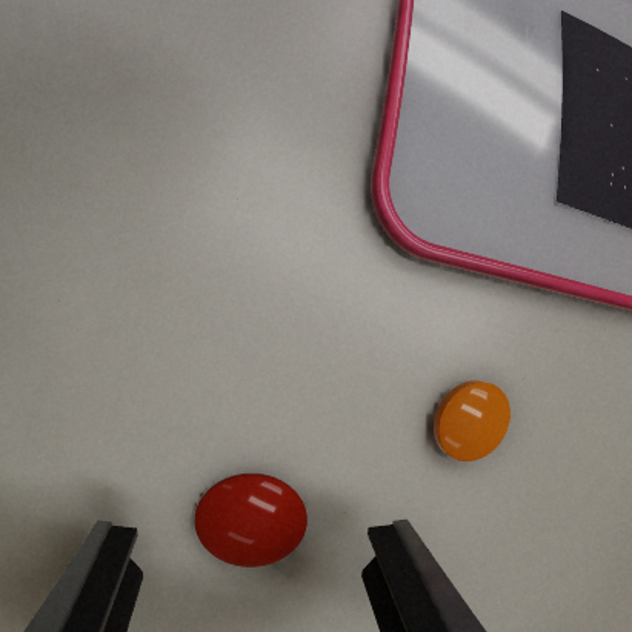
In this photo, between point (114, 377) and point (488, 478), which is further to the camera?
point (488, 478)

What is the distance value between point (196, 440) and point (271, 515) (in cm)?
3.7

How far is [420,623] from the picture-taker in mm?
89

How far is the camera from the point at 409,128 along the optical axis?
15.3 cm

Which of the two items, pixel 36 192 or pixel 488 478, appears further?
pixel 488 478

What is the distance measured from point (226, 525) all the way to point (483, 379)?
10.4 centimetres

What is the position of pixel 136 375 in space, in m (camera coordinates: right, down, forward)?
(-0.060, 0.022, 0.151)

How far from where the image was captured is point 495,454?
17.3cm

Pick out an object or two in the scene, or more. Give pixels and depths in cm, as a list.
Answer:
- dark postcard (611, 103): 16.6 cm
- small orange magnet (462, 414): 15.8 cm
- red magnet (254, 506): 15.0 cm
- pink framed whiteboard (454, 209): 15.7 cm

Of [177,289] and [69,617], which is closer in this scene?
[69,617]

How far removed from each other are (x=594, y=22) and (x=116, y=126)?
221mm

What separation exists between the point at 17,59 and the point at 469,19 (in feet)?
0.605

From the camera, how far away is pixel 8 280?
142mm

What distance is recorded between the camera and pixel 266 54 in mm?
151

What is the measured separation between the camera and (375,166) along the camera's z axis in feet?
0.498

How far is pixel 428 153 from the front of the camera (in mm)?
155

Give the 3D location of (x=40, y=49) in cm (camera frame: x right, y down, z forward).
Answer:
(-10.6, -10.0, 13.7)

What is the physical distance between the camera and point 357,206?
159 mm
